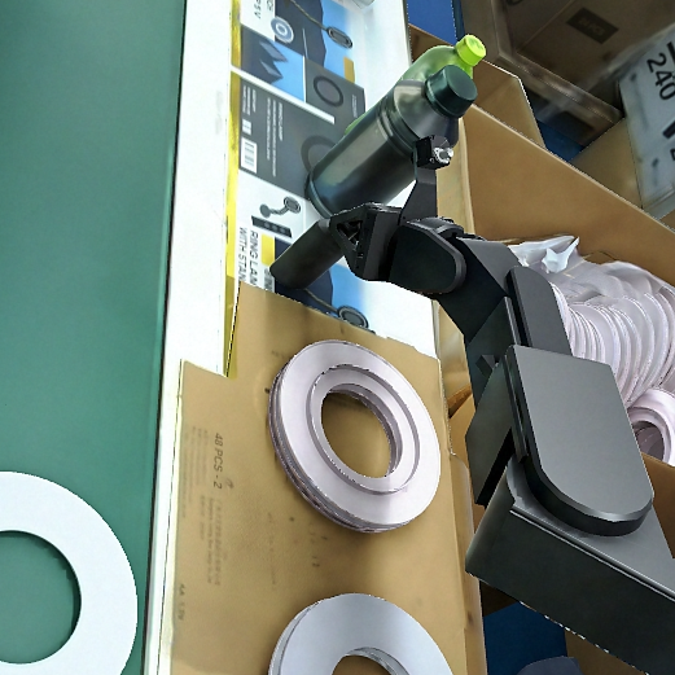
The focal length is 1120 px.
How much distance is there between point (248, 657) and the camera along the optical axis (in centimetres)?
91.8

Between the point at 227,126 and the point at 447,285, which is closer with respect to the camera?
the point at 447,285

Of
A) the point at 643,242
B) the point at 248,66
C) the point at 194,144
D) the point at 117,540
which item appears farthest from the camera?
the point at 643,242

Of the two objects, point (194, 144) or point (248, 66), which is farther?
point (248, 66)

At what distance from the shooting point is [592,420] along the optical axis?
0.745m

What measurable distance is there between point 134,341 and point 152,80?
0.337 metres

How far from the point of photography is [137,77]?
1.192 m

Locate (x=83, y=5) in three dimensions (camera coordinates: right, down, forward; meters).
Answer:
(-0.272, -0.355, 1.193)

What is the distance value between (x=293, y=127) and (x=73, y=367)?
18.49 inches

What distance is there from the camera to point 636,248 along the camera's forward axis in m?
1.665

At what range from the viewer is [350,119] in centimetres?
138.1

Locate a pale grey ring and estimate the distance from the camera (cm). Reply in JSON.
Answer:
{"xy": [377, 626], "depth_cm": 97.7}

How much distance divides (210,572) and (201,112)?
52.6cm

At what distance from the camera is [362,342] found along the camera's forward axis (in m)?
1.190

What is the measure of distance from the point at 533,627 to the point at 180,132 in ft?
4.936

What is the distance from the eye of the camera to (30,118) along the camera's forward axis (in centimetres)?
107.0

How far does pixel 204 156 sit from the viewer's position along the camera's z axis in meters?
1.185

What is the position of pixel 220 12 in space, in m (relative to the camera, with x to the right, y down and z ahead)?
(-0.139, -0.386, 1.324)
